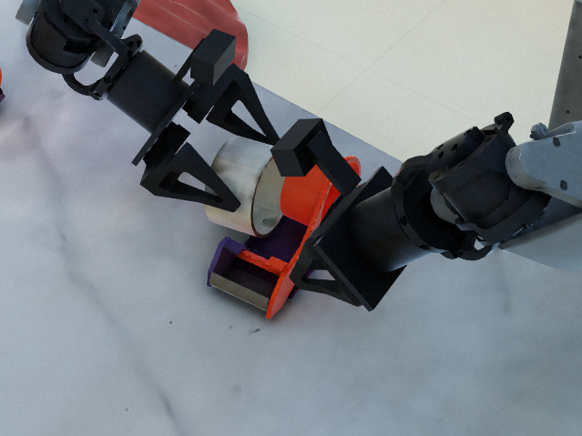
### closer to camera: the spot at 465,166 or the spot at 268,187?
spot at 465,166

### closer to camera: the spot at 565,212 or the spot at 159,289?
spot at 565,212

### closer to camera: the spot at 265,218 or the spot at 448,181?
spot at 448,181

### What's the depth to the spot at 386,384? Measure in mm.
1058

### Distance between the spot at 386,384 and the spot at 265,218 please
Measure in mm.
217

